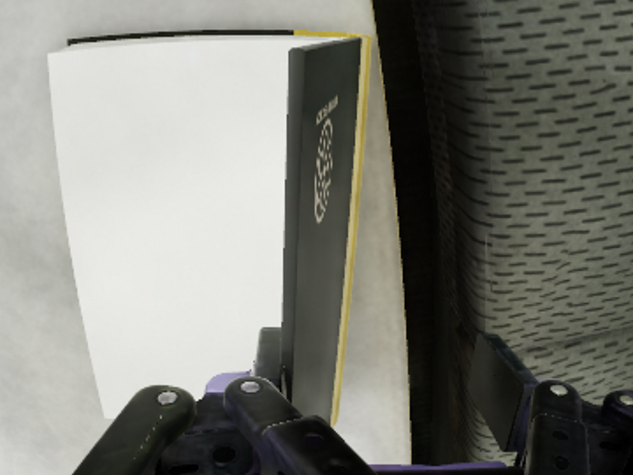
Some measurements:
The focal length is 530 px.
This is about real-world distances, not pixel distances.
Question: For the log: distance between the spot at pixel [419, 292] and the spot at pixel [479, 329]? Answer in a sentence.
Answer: The estimated distance from the spot at pixel [479, 329] to the spot at pixel [419, 292] is 40.8 cm.

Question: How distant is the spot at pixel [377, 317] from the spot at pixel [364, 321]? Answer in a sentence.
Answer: Measured in 3D, the distance from the spot at pixel [364, 321] to the spot at pixel [377, 317] is 0.9 cm.

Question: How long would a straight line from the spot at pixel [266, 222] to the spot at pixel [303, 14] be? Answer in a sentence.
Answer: The segment joining the spot at pixel [266, 222] and the spot at pixel [303, 14] has a length of 11.7 cm.

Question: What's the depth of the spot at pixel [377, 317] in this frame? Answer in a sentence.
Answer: The camera depth at the spot at pixel [377, 317] is 35.9 cm.

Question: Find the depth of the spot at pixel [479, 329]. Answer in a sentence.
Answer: As far as I can tell, the spot at pixel [479, 329] is 46.6 cm from the camera.

